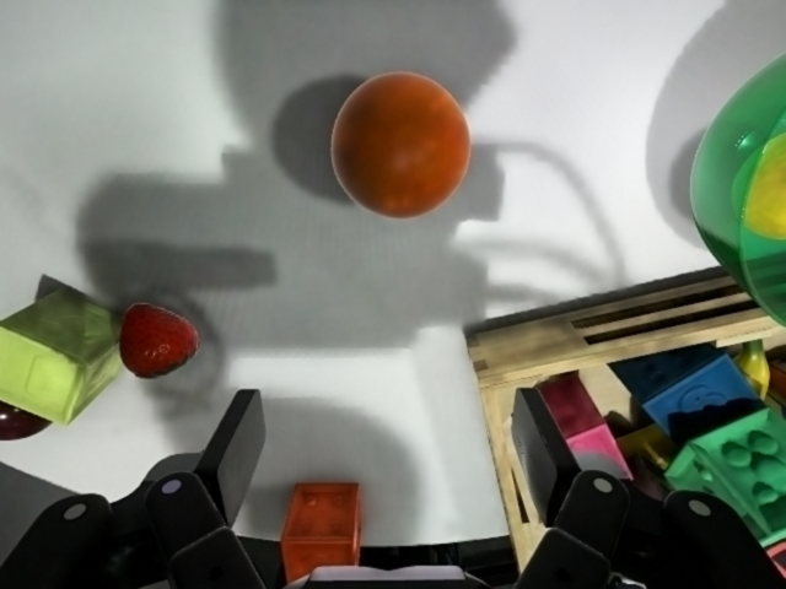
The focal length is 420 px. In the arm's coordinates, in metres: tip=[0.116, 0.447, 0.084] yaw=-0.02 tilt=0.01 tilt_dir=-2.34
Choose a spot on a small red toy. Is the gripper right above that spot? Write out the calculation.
Small red toy: at (159, 333)
Spot straight below the gripper: (392, 266)
Gap right in the image ≈ -0.144 m
Gap up in the image ≈ -0.032 m
Image right, in the arm's axes = (cos(yaw), sin(yaw)) = (cos(-0.02), sin(-0.02)) = (1.000, -0.020)
Image up, in the arm's axes = (-sin(yaw), cos(yaw)) = (0.020, 1.000)
Move = gap right · image right + gap up · image up = -0.144 · (1.000, -0.020) + (-0.032) · (0.020, 1.000) = (-0.145, -0.029) m
Target = tip + move = (0.116, 0.447) + (-0.145, -0.029) = (-0.029, 0.418) m
Length of the move = √((-0.145)² + (-0.029)²) = 0.148 m
Lined up (within 0.02 m)? 0.148 ≥ 0.02, so no
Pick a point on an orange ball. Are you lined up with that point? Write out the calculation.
Orange ball: at (409, 163)
Spot straight below the gripper: (392, 266)
Gap right in the image ≈ 0.009 m
Gap up in the image ≈ 0.073 m
Image right, in the arm's axes = (cos(yaw), sin(yaw)) = (cos(-0.02), sin(-0.02)) = (1.000, -0.020)
Image up, in the arm's axes = (-sin(yaw), cos(yaw)) = (0.020, 1.000)
Move = gap right · image right + gap up · image up = 0.009 · (1.000, -0.020) + 0.073 · (0.020, 1.000) = (0.010, 0.073) m
Target = tip + move = (0.116, 0.447) + (0.010, 0.073) = (0.126, 0.520) m
Length of the move = √(0.010² + 0.073²) = 0.074 m
Lined up (within 0.02 m)? 0.074 ≥ 0.02, so no
